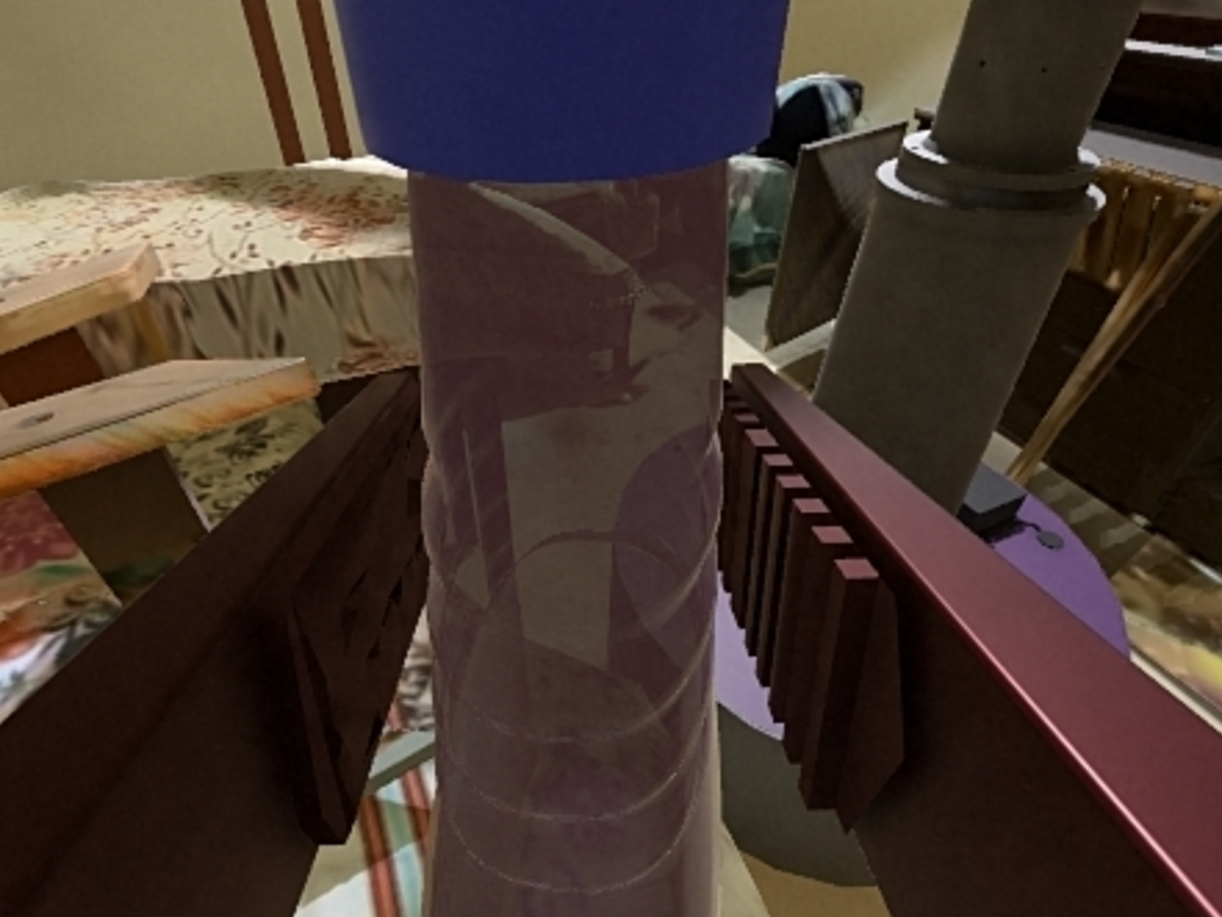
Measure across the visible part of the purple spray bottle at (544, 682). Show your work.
True size ≈ 3.1 cm
Edge pixels: (432, 682), (714, 682)
Size in pixels = 714 - 432 = 282 px
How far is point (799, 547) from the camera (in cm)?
4.7
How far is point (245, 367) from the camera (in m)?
0.232
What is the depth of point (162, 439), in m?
0.220
